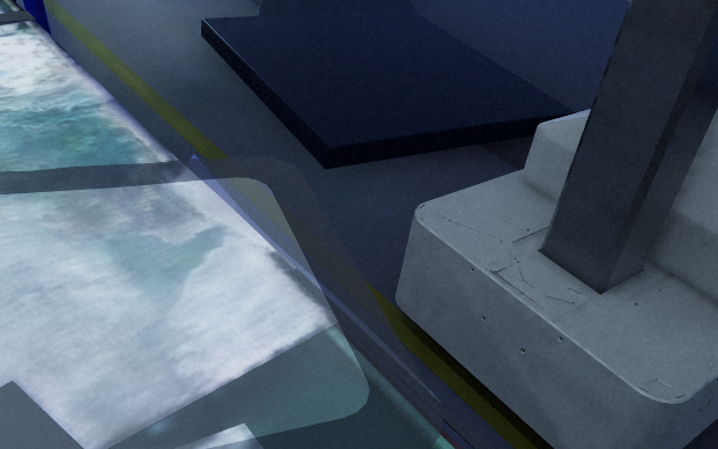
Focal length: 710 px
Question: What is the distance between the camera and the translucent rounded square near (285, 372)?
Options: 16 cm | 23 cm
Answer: 23 cm

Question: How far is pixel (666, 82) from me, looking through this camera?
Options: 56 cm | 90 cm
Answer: 90 cm

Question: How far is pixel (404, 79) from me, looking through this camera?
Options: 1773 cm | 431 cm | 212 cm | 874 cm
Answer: 212 cm

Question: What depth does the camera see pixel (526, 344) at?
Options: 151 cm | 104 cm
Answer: 104 cm

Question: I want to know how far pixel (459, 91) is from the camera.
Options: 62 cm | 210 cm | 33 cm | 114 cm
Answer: 210 cm

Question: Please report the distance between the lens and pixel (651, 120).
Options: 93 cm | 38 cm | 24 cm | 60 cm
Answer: 93 cm

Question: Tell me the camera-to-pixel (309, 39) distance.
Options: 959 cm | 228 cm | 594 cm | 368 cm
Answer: 228 cm

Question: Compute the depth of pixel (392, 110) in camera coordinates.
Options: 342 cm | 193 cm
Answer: 193 cm

